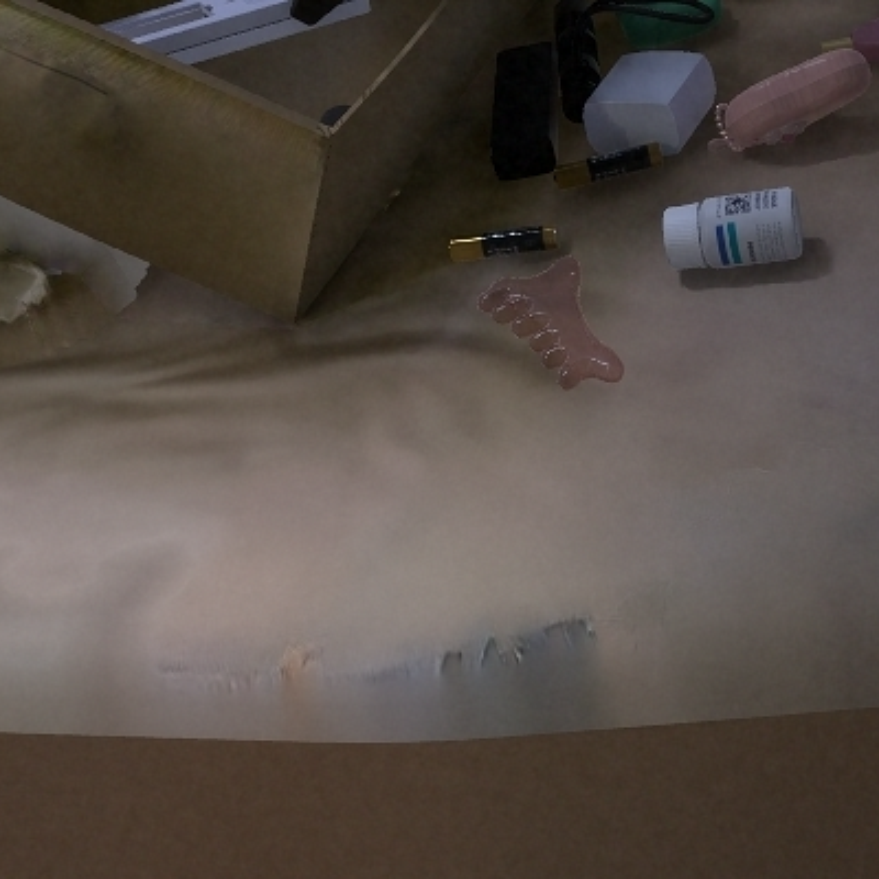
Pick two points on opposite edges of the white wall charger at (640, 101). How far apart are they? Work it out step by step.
Physical span: about 5.4 cm
Edge pixels: (587, 100), (711, 104)
Span in the image = sqrt((711 - 587)^2 + (104 - 100)^2) = 124 px
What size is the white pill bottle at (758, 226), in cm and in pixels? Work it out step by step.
Physical span: about 4.0 cm
Edge pixels: (699, 235), (801, 221)
Span in the image = sqrt((801 - 699)^2 + (235 - 221)^2) = 103 px
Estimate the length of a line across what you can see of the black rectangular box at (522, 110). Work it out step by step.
Physical span: about 2.8 cm
Edge pixels: (492, 109), (557, 112)
Span in the image = sqrt((557 - 492)^2 + (112 - 109)^2) = 65 px
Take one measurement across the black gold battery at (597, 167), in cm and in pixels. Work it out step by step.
Physical span: about 4.5 cm
Edge pixels: (553, 179), (660, 152)
Span in the image = sqrt((660 - 553)^2 + (179 - 152)^2) = 110 px
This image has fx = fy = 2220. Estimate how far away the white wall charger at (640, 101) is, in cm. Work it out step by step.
Depth = focal length * physical span / span in the image = 2220 * 5.4 / 124 = 96.7 cm
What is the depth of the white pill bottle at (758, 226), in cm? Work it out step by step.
Depth = focal length * physical span / span in the image = 2220 * 4.0 / 103 = 86.2 cm
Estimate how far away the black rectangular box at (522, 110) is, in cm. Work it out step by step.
Depth = focal length * physical span / span in the image = 2220 * 2.8 / 65 = 95.6 cm
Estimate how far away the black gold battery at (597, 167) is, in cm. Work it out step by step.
Depth = focal length * physical span / span in the image = 2220 * 4.5 / 110 = 90.8 cm
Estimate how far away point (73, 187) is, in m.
0.92
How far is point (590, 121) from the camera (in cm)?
93.1
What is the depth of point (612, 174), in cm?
91.7
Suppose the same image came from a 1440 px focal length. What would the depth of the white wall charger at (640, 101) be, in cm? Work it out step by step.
Depth = focal length * physical span / span in the image = 1440 * 5.4 / 124 = 62.7 cm
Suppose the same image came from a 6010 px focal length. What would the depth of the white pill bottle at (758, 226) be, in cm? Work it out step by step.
Depth = focal length * physical span / span in the image = 6010 * 4.0 / 103 = 233.4 cm
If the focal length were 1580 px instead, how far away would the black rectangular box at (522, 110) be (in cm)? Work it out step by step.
Depth = focal length * physical span / span in the image = 1580 * 2.8 / 65 = 68.1 cm
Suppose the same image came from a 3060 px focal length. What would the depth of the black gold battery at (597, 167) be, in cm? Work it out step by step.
Depth = focal length * physical span / span in the image = 3060 * 4.5 / 110 = 125.2 cm
